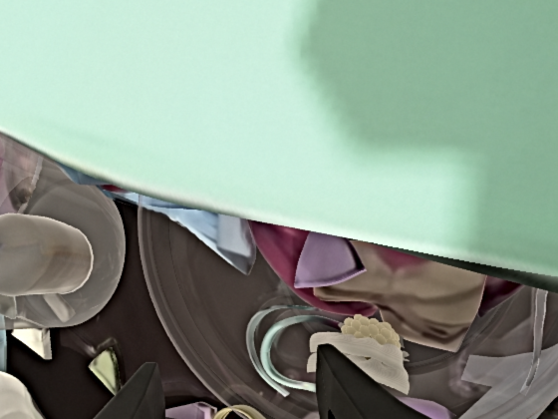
Q: Sideways, where's the spot at pixel (208, 408) compared to the fingertips in centimetres? Round it.
A: Maybe 1 centimetre left.
Q: Approach-axis distance from fingertips to the spot at pixel (208, 408), please. I need it in centimetres. Round it.
A: Close to 9 centimetres.
Q: To aim at the spot at pixel (208, 408), must I shift up or down in what my camera sees?
A: I'd say down.
